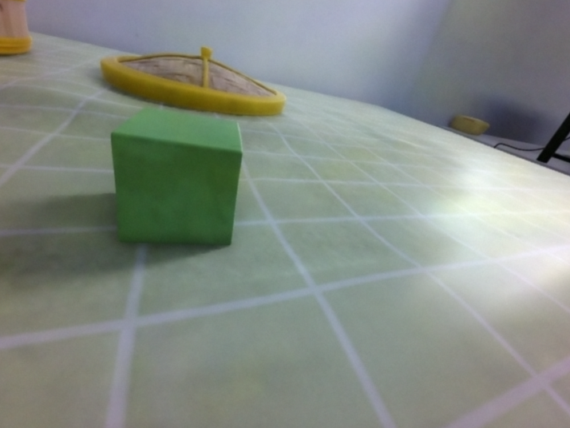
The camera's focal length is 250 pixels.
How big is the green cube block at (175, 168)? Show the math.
Physical size ≈ 4.6 cm
Edge pixels: (174, 243), (177, 111)
Size in the image = √((177 − 174)² + (243 − 111)²) = 132 px
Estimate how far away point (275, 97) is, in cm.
30.7
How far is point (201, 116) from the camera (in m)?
0.095
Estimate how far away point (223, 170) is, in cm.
7.4
